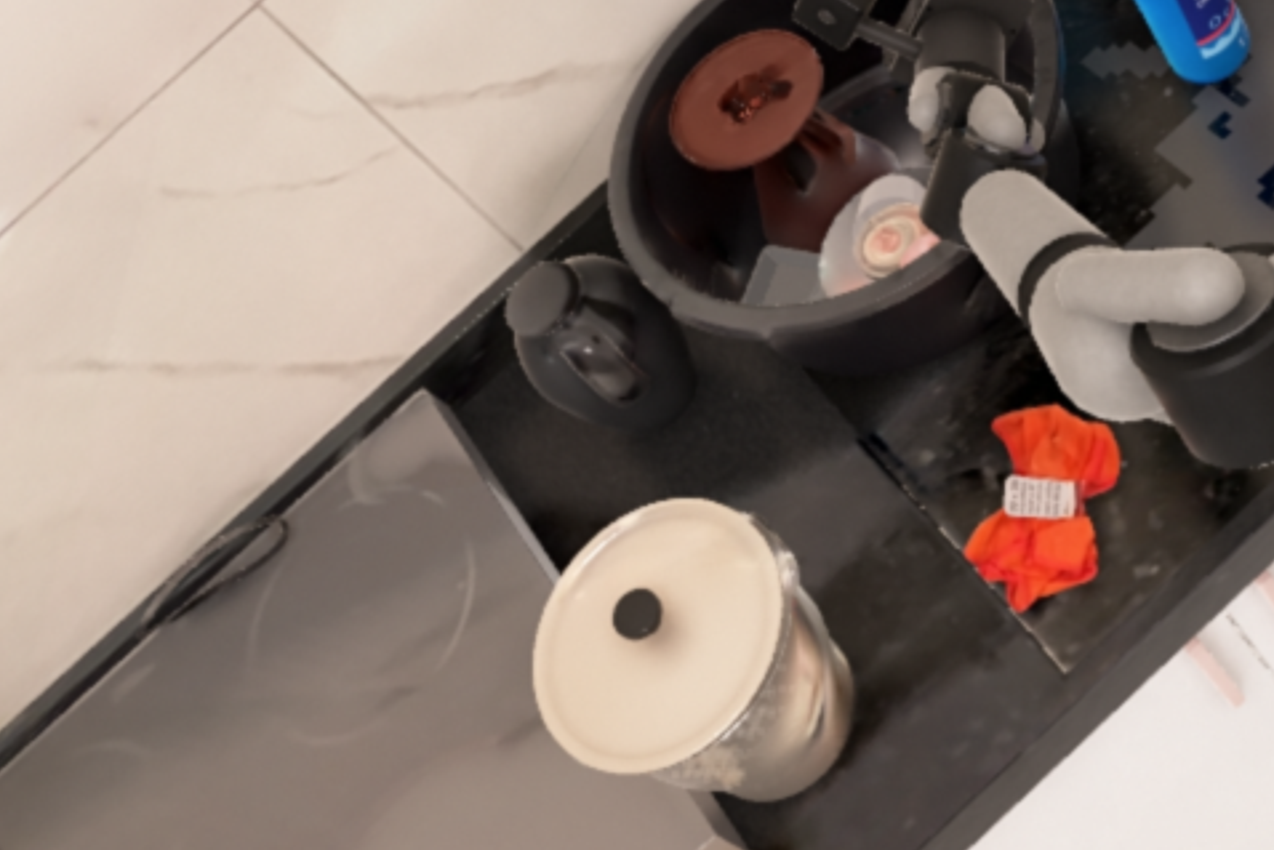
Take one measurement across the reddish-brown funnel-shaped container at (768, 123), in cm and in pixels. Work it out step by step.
Physical size ≈ 16.5 cm
Endpoints: (706, 58), (847, 204)
Size in pixels = √((847 - 706)² + (204 - 58)²) = 203 px
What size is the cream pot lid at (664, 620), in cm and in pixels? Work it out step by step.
Physical size ≈ 18.3 cm
Endpoints: (592, 767), (722, 506)
Size in pixels = √((722 - 592)² + (767 - 506)²) = 292 px
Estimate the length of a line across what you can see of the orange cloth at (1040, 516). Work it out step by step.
Physical size ≈ 15.5 cm
Endpoints: (1020, 612), (1063, 410)
Size in pixels = √((1063 - 1020)² + (612 - 410)²) = 207 px
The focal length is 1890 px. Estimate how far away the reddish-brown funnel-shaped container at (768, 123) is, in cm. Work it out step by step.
Depth = focal length × physical size / size in pixels = 1890 × 16.5 / 203 = 153.6 cm
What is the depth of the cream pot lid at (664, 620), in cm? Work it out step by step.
Depth = focal length × physical size / size in pixels = 1890 × 18.3 / 292 = 118.4 cm
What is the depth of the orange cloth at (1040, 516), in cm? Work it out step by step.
Depth = focal length × physical size / size in pixels = 1890 × 15.5 / 207 = 141.5 cm
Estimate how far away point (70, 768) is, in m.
1.554
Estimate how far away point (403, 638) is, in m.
1.473
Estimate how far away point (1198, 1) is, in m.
1.429
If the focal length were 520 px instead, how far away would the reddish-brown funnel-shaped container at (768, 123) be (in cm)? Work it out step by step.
Depth = focal length × physical size / size in pixels = 520 × 16.5 / 203 = 42.3 cm
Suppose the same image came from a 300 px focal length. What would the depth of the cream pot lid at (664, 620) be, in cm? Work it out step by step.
Depth = focal length × physical size / size in pixels = 300 × 18.3 / 292 = 18.8 cm
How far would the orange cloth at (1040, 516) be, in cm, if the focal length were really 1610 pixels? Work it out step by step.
Depth = focal length × physical size / size in pixels = 1610 × 15.5 / 207 = 120.6 cm
